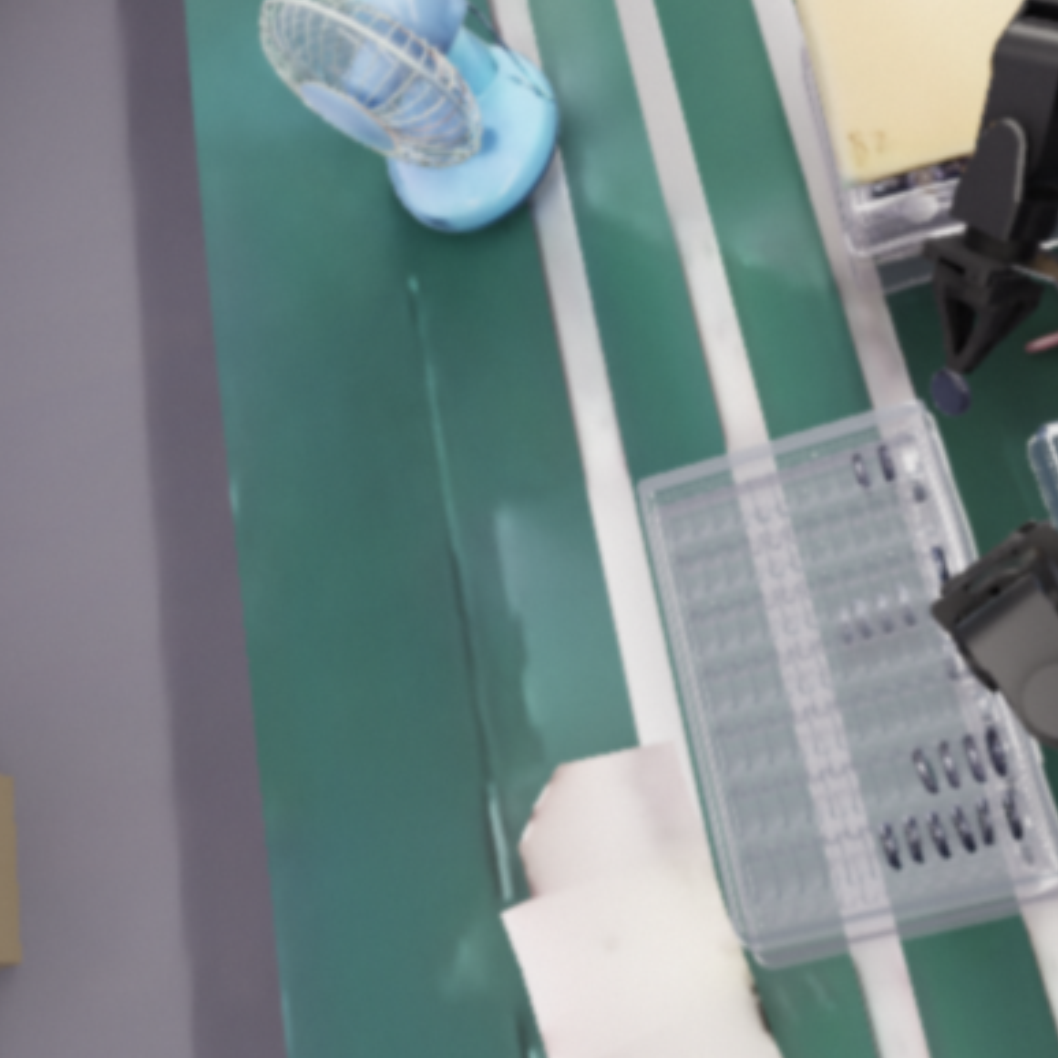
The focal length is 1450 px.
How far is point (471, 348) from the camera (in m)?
1.538
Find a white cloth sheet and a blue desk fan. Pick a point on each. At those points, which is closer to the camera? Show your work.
White cloth sheet: at (649, 1032), depth ≈ 125.7 cm
Blue desk fan: at (438, 143), depth ≈ 143.9 cm
Compare the depths: 125.7 < 143.9
Closer: white cloth sheet
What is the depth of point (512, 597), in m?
1.430
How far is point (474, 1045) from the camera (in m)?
1.300
